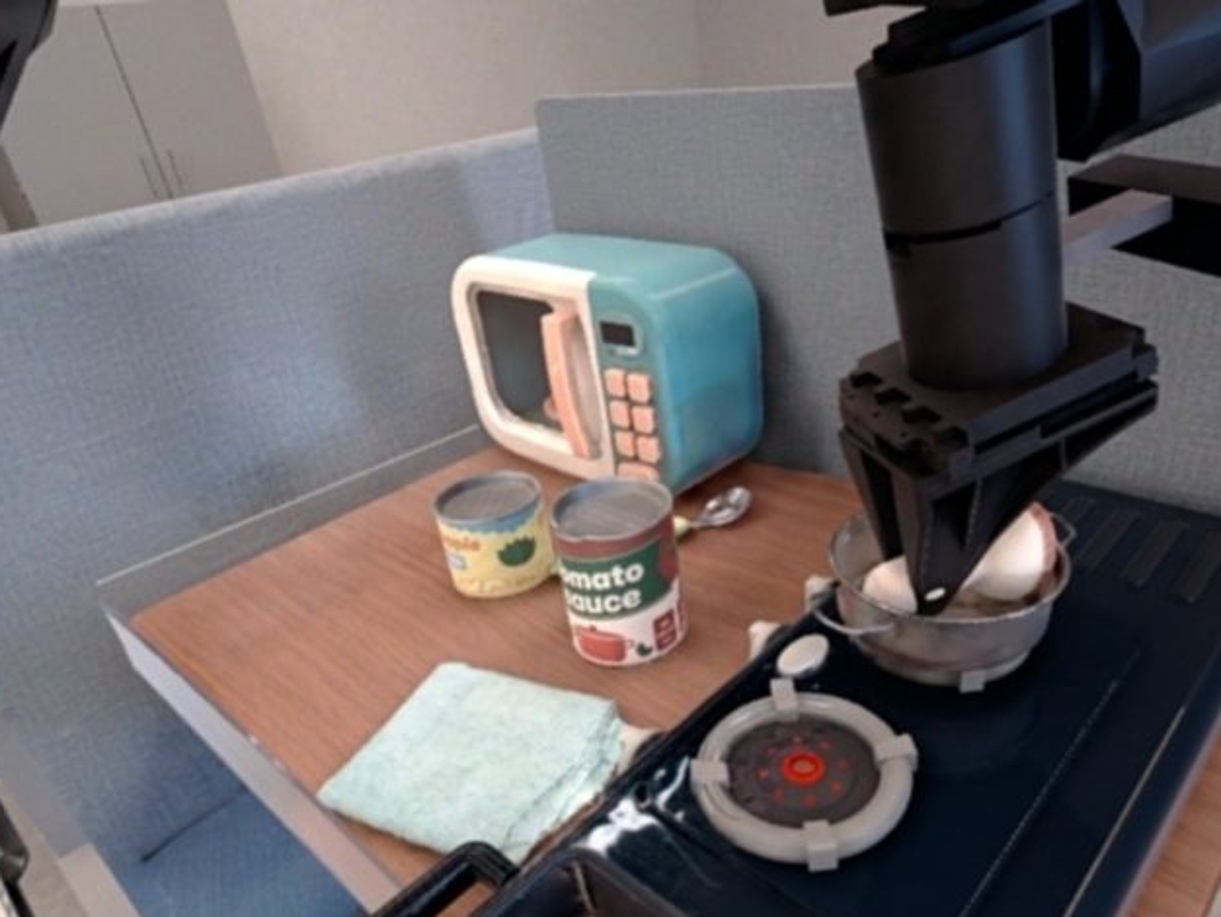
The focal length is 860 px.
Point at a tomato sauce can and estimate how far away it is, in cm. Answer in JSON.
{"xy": [605, 601], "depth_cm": 44.0}
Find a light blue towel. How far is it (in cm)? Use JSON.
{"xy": [447, 779], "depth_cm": 39.5}
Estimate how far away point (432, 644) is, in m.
0.499
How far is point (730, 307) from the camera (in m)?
0.569
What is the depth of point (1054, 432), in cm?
30.6
